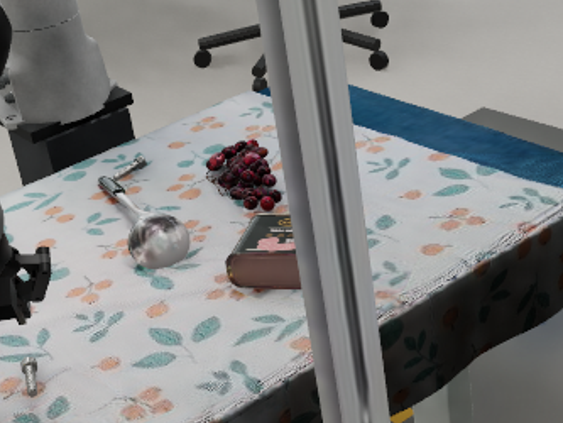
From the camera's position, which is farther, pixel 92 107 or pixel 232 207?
pixel 92 107

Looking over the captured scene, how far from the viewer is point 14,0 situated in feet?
5.344

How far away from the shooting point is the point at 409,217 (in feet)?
4.363

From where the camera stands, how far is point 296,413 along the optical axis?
3.664 ft

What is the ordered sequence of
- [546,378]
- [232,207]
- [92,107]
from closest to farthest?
[232,207] → [92,107] → [546,378]

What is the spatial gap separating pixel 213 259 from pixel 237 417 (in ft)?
0.893

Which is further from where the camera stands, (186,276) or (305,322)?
(186,276)

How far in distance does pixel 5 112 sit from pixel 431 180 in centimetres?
69.1

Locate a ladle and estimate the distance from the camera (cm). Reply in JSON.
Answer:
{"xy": [166, 244], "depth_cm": 130.3}

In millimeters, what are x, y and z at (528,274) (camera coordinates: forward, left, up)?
(1283, -265, -68)

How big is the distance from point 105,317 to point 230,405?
0.224 meters

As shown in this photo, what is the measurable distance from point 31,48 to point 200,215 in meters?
0.431

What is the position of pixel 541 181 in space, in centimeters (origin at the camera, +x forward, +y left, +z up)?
(136.7, -29.7, 3.4)

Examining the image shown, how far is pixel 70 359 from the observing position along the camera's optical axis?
3.845 ft

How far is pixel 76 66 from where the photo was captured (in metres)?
1.690

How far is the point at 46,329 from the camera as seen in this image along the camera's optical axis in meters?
1.228

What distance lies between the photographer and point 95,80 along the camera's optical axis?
5.658ft

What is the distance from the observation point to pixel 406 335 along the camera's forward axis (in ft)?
3.879
